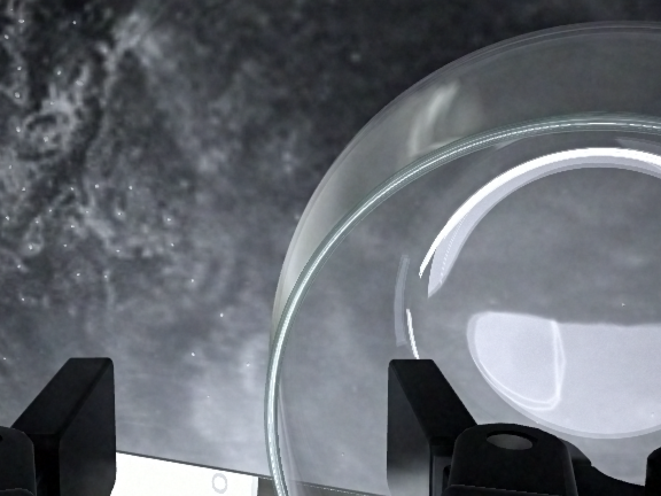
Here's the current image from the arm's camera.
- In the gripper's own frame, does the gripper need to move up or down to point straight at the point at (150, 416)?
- down
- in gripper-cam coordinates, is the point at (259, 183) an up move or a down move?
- up
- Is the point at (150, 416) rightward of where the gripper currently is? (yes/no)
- no
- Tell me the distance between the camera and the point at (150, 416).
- 0.249 metres
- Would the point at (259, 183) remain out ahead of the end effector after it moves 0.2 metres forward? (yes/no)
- no
